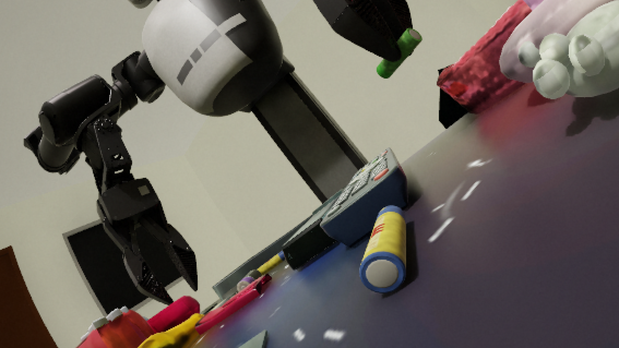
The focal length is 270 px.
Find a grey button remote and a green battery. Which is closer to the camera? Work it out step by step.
Grey button remote: at (354, 215), depth ≈ 12.0 cm
Green battery: at (407, 37), depth ≈ 17.9 cm
Comparison: 12.0 < 17.9
Answer: grey button remote
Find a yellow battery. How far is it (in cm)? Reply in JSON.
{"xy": [383, 272], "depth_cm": 5.5}
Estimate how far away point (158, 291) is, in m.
0.26
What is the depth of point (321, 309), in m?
0.08
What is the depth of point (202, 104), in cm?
47.6
